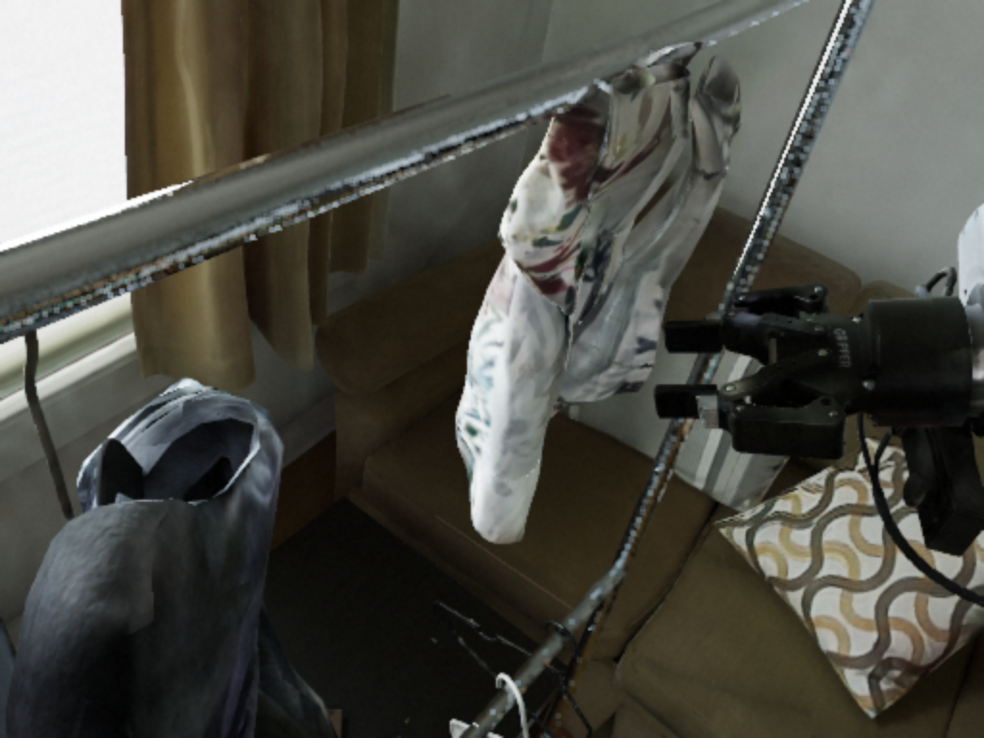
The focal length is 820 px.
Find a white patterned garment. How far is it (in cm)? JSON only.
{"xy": [614, 298], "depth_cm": 49.8}
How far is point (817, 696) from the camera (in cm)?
149.5
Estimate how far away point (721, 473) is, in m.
1.813
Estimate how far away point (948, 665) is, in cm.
159.1
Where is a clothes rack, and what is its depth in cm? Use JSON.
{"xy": [148, 231], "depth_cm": 21.6}
